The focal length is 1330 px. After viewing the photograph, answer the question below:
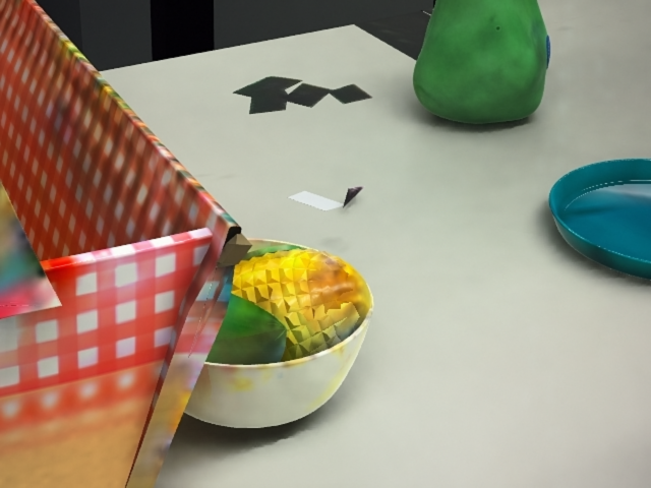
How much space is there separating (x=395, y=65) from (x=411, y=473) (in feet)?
1.156

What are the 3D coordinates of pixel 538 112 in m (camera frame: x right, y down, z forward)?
(0.107, -0.066, 0.668)

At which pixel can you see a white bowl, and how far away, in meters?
(322, 372), 0.407 meters

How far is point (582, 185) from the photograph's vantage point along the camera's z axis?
0.584 metres

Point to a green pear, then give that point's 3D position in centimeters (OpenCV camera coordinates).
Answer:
(508,37), at (8.5, -9.7, 62.1)

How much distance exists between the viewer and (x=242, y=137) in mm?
633

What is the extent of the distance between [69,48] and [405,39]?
341 mm

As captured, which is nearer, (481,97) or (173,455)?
(173,455)

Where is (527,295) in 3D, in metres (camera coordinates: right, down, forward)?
(0.078, 0.020, 0.509)

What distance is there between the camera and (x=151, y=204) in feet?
1.236

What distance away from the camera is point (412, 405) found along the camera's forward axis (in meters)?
0.444

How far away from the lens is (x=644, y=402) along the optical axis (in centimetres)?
44.9

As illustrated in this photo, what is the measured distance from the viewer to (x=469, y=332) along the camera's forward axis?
19.08 inches

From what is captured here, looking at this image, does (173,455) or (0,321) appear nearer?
(0,321)

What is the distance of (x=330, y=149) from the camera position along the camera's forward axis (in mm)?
623

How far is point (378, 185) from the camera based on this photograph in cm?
59.1

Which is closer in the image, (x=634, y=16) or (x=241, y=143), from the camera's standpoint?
(x=241, y=143)

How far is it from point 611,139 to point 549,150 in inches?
1.39
